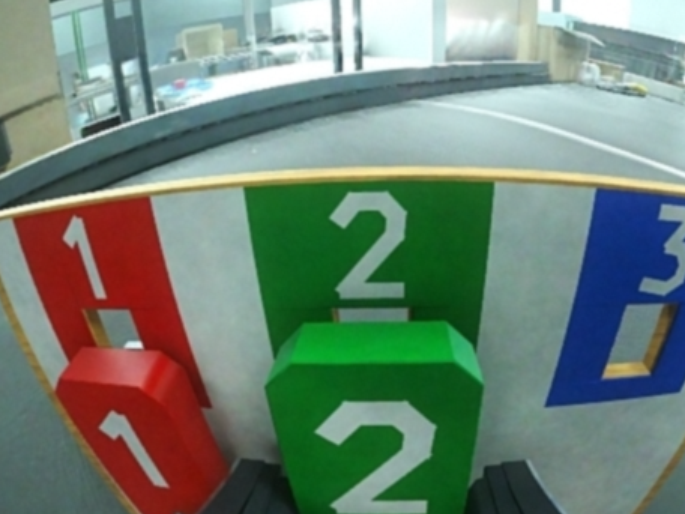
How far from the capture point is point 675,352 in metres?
0.075

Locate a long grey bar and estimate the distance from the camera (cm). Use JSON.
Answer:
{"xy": [3, 185], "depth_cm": 49.4}

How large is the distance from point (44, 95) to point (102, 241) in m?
0.785

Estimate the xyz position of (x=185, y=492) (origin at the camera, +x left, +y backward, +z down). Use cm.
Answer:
(4.3, -9.3, 6.0)

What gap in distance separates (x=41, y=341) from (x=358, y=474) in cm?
9.1

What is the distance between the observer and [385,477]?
0.067 metres

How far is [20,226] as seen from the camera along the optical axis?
7.7 centimetres

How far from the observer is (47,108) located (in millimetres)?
621

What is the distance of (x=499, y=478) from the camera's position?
3.00 inches

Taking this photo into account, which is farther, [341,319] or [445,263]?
[341,319]

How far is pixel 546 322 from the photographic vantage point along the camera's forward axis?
0.247 ft

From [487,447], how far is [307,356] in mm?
61

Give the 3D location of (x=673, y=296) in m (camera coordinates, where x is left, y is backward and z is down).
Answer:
(-0.071, -0.069, 0.007)

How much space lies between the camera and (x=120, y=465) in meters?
0.091

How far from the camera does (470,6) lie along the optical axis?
1367 mm

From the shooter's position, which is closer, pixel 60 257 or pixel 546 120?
pixel 60 257

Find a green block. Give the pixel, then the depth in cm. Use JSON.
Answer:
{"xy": [347, 454], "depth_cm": 6.6}

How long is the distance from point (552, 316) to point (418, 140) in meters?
0.631

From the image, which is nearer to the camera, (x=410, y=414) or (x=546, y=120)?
(x=410, y=414)
